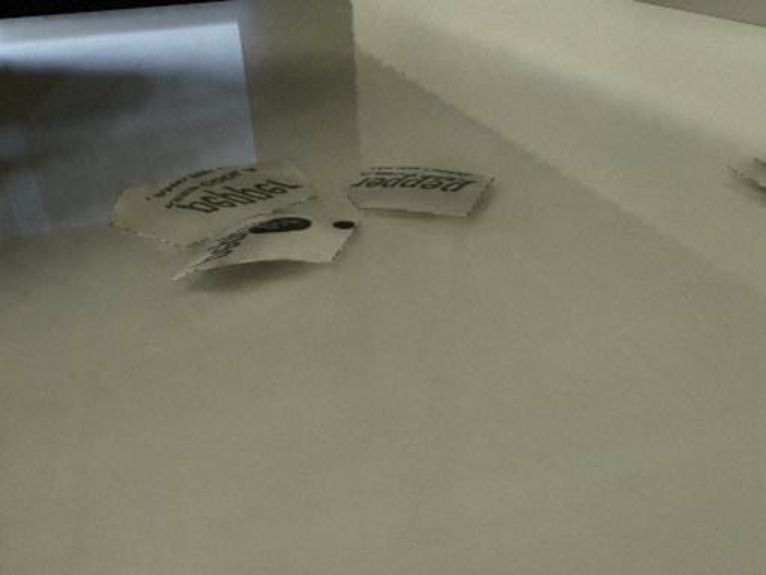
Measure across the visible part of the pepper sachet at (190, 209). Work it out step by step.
Real span ≈ 3.7 cm
Opposite edges: (119, 228), (306, 179)
Apparent span = √((306 - 119)² + (228 - 179)²) = 193 px
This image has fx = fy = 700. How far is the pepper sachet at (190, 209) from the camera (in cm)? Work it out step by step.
Distance = focal length × real span / apparent span = 700 × 3.7 / 193 = 13.4 cm
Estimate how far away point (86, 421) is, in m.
0.083
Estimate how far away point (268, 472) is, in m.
0.074
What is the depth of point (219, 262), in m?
0.105
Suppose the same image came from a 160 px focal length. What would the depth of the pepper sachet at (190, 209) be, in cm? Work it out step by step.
Distance = focal length × real span / apparent span = 160 × 3.7 / 193 = 3.1 cm
